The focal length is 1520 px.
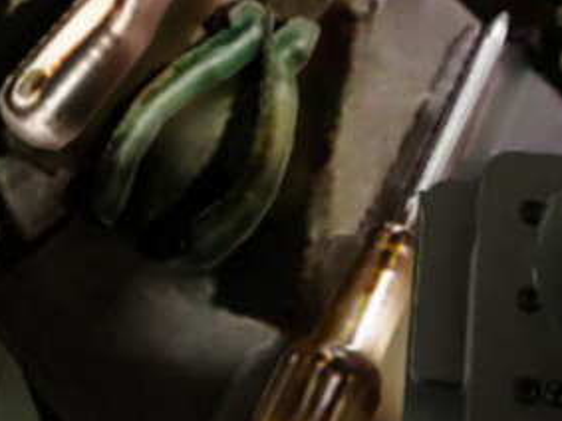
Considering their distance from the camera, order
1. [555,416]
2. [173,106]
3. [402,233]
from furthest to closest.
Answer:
[173,106], [402,233], [555,416]

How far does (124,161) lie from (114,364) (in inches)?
2.97

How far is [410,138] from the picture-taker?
1.904 feet

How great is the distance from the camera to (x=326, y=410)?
0.507 metres

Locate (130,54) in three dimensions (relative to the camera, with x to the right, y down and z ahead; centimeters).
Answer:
(-5.7, -5.9, 57.3)

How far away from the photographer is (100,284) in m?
0.561

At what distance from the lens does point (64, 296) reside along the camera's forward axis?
0.560 m

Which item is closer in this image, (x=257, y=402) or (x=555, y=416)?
(x=555, y=416)

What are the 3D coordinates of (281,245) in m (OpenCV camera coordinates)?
(0.000, 0.013, 0.565)

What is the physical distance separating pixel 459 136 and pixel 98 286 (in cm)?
14.8

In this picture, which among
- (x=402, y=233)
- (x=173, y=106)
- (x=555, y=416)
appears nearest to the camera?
(x=555, y=416)

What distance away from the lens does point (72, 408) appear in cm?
54.4

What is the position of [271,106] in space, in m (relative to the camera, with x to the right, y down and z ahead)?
(-0.004, -0.039, 0.569)

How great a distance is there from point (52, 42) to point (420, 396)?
28.2 cm

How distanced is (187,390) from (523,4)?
0.663 feet

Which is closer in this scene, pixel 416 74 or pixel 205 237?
pixel 205 237

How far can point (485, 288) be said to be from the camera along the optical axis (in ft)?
1.011

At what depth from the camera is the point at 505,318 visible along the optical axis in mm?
306

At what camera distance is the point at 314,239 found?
1.857 ft

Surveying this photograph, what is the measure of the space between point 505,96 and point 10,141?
192 mm

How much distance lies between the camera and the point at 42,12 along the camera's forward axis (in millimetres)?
605

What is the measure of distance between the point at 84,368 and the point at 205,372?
44 mm
